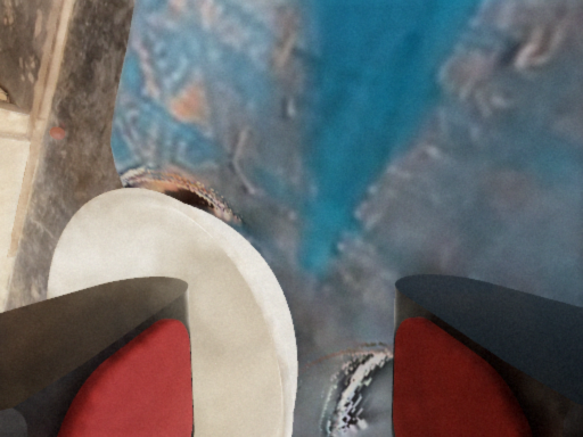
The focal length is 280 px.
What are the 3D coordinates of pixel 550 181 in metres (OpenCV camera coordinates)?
(0.070, -0.010, 0.076)

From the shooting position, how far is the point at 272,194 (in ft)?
0.35

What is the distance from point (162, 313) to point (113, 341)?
0.041 ft

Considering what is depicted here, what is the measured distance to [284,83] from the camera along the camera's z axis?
95 millimetres

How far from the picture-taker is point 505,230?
8.1 centimetres

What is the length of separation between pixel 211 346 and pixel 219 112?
0.10 m

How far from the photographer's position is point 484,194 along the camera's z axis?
0.08 m

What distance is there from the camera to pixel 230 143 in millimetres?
104

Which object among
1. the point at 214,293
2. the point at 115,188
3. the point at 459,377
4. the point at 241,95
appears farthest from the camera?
the point at 115,188

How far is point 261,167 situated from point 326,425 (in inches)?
4.16

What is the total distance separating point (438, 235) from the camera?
88mm

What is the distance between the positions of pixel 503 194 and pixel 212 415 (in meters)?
0.12

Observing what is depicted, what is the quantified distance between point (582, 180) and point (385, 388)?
8.8 cm

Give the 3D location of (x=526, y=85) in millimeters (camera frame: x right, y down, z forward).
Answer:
(63, -36, 75)

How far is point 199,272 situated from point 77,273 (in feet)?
0.14

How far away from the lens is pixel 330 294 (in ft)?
0.35

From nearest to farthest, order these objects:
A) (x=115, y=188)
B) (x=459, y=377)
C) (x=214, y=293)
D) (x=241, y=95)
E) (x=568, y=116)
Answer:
(x=459, y=377) < (x=568, y=116) < (x=241, y=95) < (x=214, y=293) < (x=115, y=188)

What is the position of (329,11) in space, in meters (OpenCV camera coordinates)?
(0.012, -0.064, 0.087)

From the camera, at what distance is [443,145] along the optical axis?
0.280 feet

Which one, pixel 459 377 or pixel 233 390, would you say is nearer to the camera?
pixel 459 377

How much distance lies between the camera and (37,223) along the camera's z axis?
1.09m

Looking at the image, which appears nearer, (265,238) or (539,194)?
(539,194)

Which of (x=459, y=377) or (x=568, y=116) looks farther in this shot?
(x=568, y=116)
